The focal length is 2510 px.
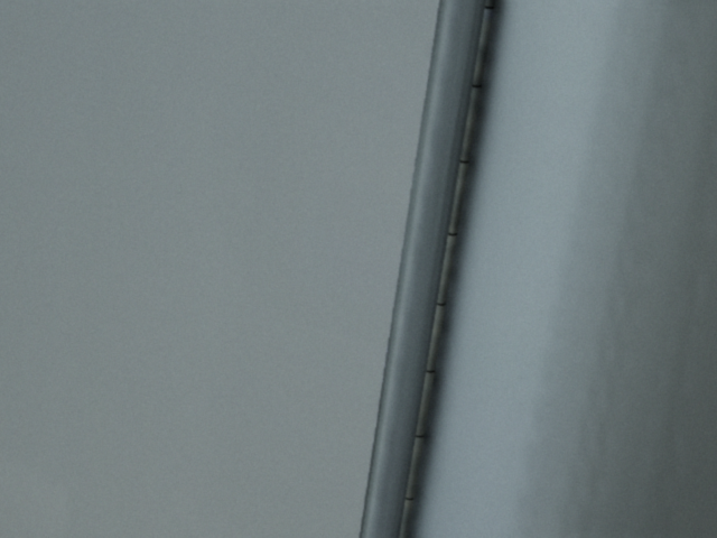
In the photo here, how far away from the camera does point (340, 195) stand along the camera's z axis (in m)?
0.694

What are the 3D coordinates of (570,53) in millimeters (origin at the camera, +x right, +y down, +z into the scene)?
(56, -56, 657)

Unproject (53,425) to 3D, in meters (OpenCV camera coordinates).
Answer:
(-0.094, 0.048, 0.775)

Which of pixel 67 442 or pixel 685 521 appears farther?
pixel 67 442

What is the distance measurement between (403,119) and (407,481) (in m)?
0.158

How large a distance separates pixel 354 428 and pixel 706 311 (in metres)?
0.157

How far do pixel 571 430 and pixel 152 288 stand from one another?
134mm

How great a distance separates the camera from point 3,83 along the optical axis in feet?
2.341

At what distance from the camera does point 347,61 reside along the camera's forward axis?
26.41 inches

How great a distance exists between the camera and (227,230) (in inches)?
28.08

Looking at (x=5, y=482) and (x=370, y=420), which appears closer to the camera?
(x=370, y=420)

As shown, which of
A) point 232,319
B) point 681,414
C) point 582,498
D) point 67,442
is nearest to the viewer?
point 681,414

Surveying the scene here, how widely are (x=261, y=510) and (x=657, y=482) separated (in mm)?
162

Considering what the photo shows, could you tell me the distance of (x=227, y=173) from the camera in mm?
703

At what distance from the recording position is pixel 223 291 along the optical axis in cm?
72.5

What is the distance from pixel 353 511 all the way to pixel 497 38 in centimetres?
15.2

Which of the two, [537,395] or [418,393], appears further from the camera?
[418,393]

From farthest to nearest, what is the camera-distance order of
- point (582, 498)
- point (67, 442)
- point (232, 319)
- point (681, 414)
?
point (67, 442)
point (232, 319)
point (582, 498)
point (681, 414)

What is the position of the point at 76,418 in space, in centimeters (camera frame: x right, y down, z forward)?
(-8.7, 4.6, 77.0)

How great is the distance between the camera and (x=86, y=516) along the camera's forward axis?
789 mm

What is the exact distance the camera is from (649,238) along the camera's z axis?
2.068ft

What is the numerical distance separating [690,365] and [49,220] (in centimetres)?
21.0

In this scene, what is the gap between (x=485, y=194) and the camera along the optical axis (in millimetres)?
718
